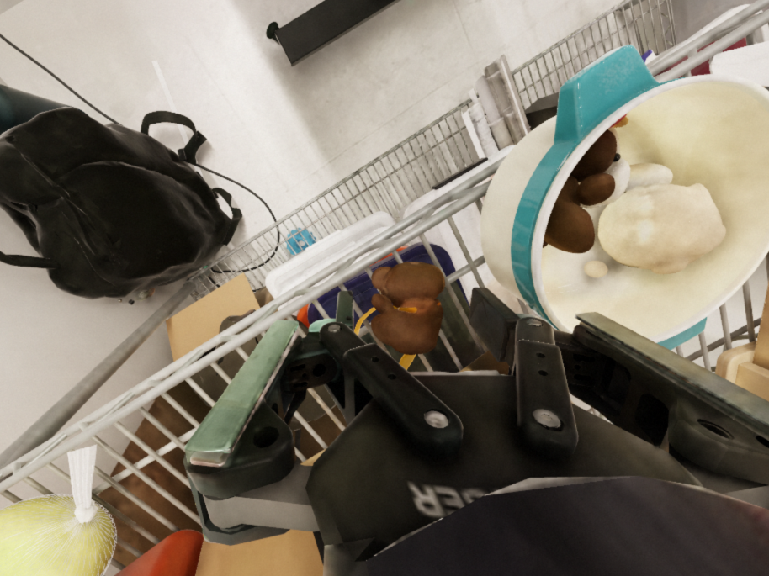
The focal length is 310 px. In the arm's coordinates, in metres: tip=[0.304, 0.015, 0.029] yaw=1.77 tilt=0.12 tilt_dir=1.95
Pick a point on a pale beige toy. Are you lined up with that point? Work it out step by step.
Pale beige toy: at (649, 218)
Spot straight below the gripper: (405, 297)
Offset right in the image ≈ 0.133 m
Offset up in the image ≈ 0.042 m
Image right, in the arm's axes = (cos(yaw), sin(yaw)) = (cos(1.77), sin(1.77)) = (-0.198, 0.980)
Image up, in the arm's axes = (-sin(yaw), cos(yaw)) = (-0.980, -0.198)
Move = offset right · image right + offset up · image up = 0.133 · (-0.198, 0.980) + 0.042 · (-0.980, -0.198) = (-0.067, 0.122) m
New position = tip + move = (0.304, 0.015) + (-0.067, 0.122) = (0.237, 0.137) m
Length of the move = √((-0.067)² + 0.122²) = 0.139 m
Lined up (within 0.02 m)? 0.139 ≥ 0.02, so no
